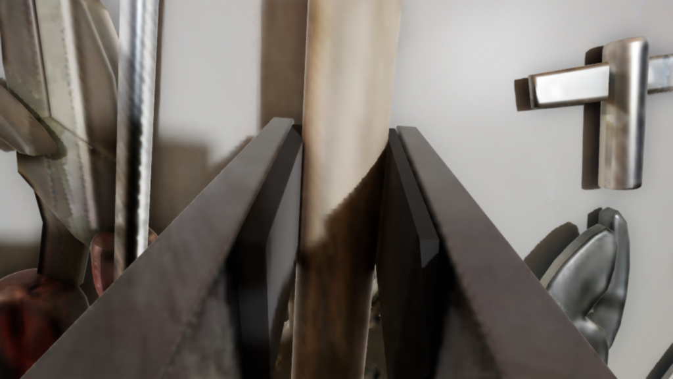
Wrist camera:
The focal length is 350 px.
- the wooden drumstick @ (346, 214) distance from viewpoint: 6.0 centimetres
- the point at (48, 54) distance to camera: 8.4 centimetres
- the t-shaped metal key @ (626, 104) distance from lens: 8.8 centimetres
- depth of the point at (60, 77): 8.5 centimetres
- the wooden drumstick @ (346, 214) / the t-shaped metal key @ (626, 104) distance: 8.1 centimetres
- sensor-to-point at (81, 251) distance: 10.0 centimetres
